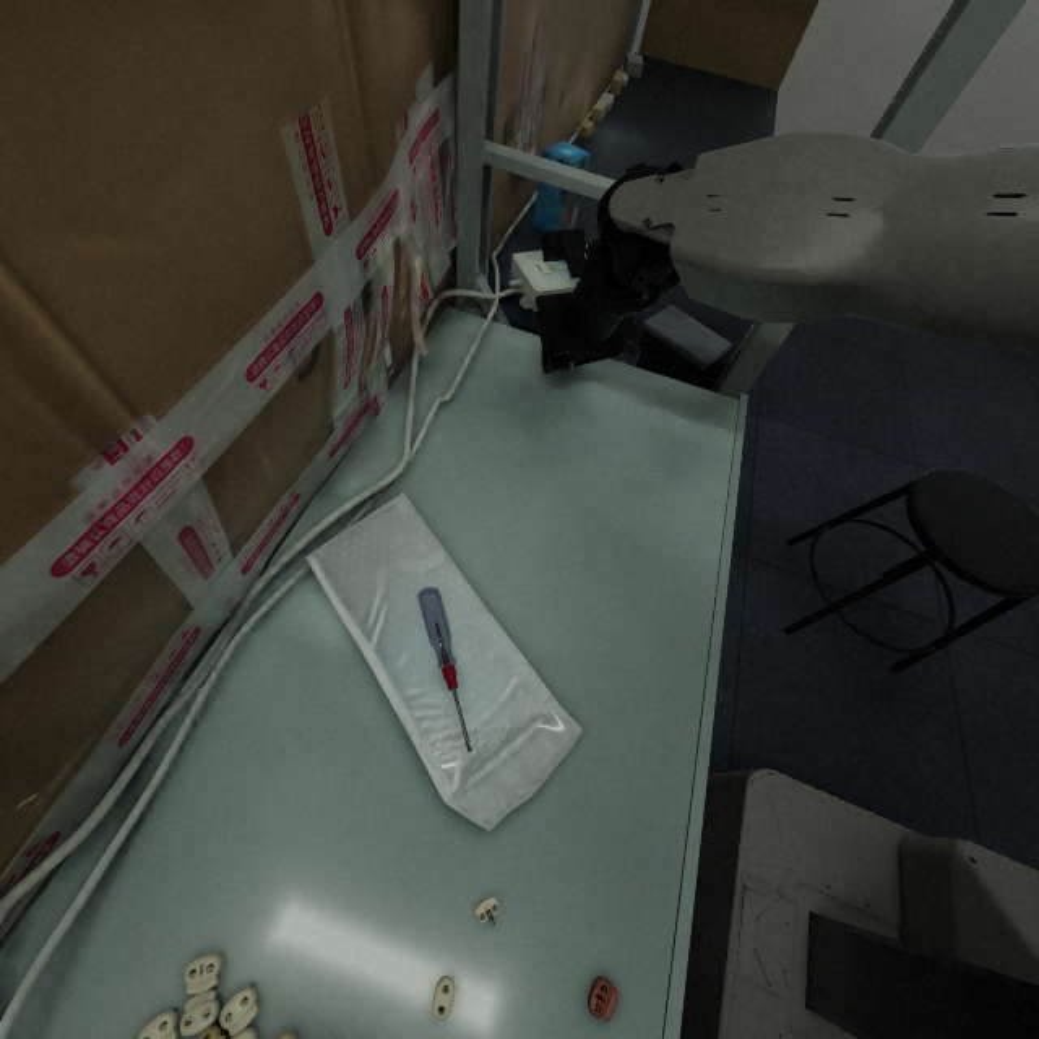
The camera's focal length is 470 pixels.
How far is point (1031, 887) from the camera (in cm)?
71.4
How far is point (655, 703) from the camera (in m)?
0.397
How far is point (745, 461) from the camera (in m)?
1.610
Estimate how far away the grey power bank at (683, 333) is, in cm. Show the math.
Real size ≈ 10.6 cm
Endpoints: (656, 314), (718, 357)
Size in pixels = sqrt((718 - 656)^2 + (357 - 314)^2) = 75 px
Depth = focal length * real size / size in pixels = 470 * 10.6 / 75 = 66.4 cm
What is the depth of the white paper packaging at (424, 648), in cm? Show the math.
Real size ≈ 27.0 cm
Endpoints: (338, 534), (534, 793)
Size in pixels = sqrt((534 - 338)^2 + (793 - 534)^2) = 325 px
Depth = focal length * real size / size in pixels = 470 * 27.0 / 325 = 39.0 cm
